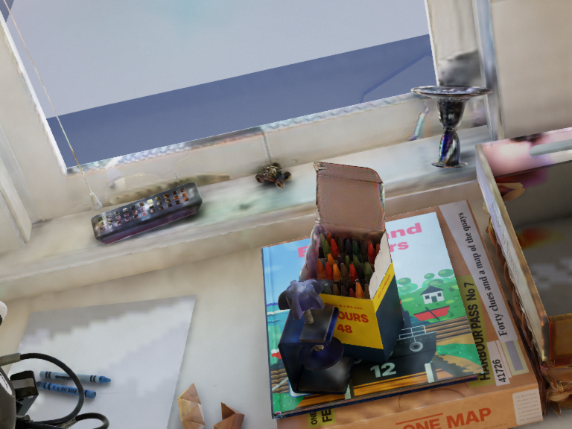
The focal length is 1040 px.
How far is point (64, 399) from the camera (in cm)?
116.4
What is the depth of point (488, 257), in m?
1.114
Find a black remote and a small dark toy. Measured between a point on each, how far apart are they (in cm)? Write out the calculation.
Black remote: at (157, 205), depth ~ 126.3 cm
Small dark toy: at (282, 178), depth ~ 126.5 cm
Difference across the image ~ 15.6 cm
Depth difference = 126.5 - 126.3 = 0.2 cm
Total distance = sqrt(difference across the image**2 + depth difference**2) = sqrt(15.6**2 + 0.2**2) = 15.6 cm
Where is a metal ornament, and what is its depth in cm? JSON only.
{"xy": [450, 117], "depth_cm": 118.8}
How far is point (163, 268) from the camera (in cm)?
131.6
